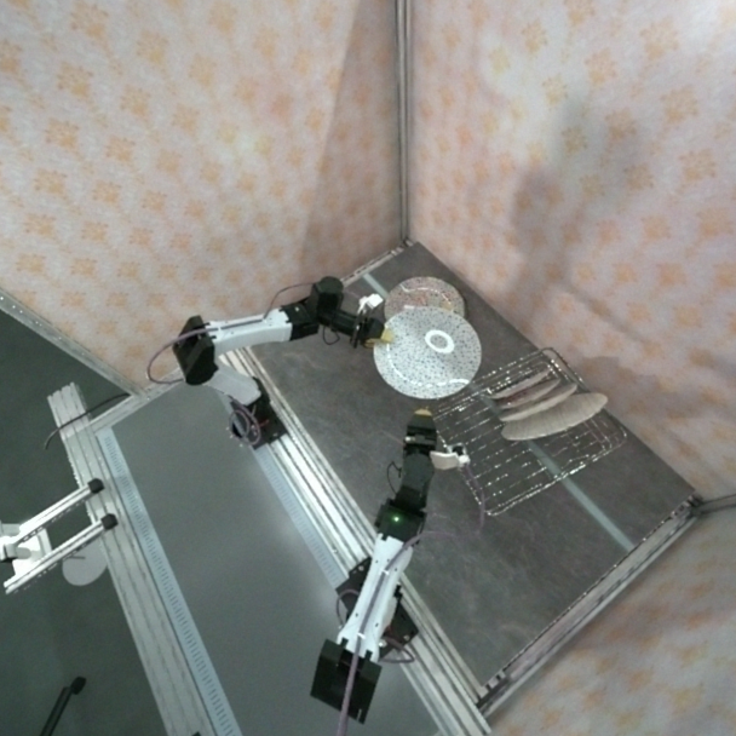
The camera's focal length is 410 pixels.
Which has more distance from the camera: pixel <35, 272> or pixel <90, 724>?
=> pixel <90, 724>
what is distance of pixel <443, 1> to the camera
[centimetres] A rough figure will do.
=> 85 centimetres
How far is pixel <512, 541> from me, looking through this camera? [centimetres] A rough figure will do.
=> 101 centimetres
Say the depth of pixel <464, 425>. [centimetres] A rough figure will do.
=> 115 centimetres
Estimate how far from the lens pixel <459, 587> is. [centimetres] A rough figure will do.
=> 97 centimetres
